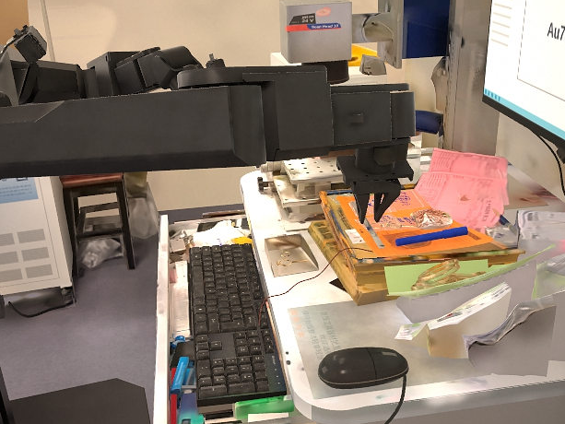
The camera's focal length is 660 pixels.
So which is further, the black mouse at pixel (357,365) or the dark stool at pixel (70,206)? the dark stool
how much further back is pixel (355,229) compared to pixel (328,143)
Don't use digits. twenty-eight centimetres
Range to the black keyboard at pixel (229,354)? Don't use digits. ninety-four centimetres
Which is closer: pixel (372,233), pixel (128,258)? pixel (372,233)
